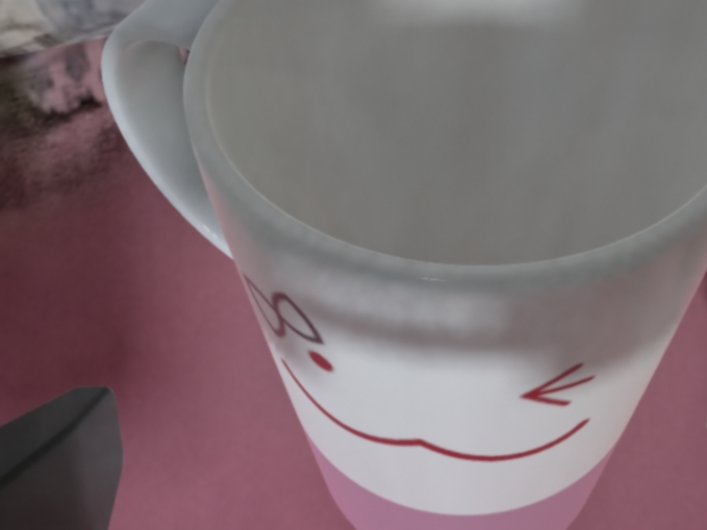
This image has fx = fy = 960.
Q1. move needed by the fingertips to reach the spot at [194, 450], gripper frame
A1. Left: 2.4 in, down: 3.0 in, forward: 4.6 in

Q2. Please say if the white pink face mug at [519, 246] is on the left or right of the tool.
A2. Right

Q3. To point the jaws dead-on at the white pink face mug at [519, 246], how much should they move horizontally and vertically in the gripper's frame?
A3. Right: 0.7 in, down: 0.6 in

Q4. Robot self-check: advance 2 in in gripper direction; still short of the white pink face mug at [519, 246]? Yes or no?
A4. Yes

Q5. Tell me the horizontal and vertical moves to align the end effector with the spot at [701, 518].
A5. Right: 2.4 in, down: 3.2 in

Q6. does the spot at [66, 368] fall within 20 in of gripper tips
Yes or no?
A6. Yes

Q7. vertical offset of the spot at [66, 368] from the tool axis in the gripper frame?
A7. Down: 2.4 in

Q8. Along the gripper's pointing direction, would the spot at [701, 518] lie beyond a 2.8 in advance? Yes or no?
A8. Yes

